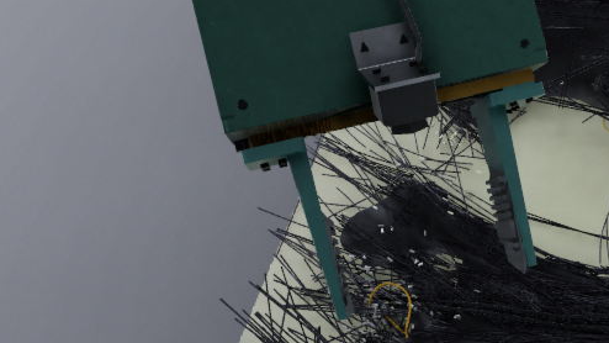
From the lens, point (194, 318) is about 1.4 m away.
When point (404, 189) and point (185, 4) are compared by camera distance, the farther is point (185, 4).
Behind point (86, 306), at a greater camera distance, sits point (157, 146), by 0.2 m.
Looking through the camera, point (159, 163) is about 1.7 m away.
